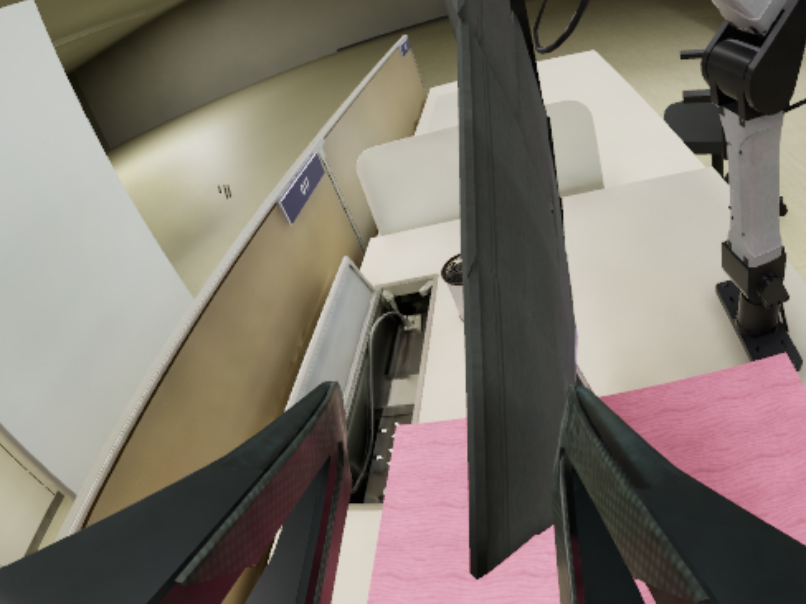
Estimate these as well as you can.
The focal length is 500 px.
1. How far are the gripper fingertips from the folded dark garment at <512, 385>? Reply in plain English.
The fingertips are 42 millimeters from the folded dark garment.
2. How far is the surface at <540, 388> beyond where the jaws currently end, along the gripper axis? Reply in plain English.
About 61 millimeters.
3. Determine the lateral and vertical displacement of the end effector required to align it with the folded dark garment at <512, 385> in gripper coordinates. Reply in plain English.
To center the folded dark garment at <512, 385> on the tool axis, the gripper moves 17 millimeters to the right and 21 millimeters down.
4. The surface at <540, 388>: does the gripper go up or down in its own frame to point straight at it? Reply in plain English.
In the gripper frame, the vertical direction toward the surface at <540, 388> is down.
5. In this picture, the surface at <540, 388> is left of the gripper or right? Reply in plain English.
It's right for the surface at <540, 388>.
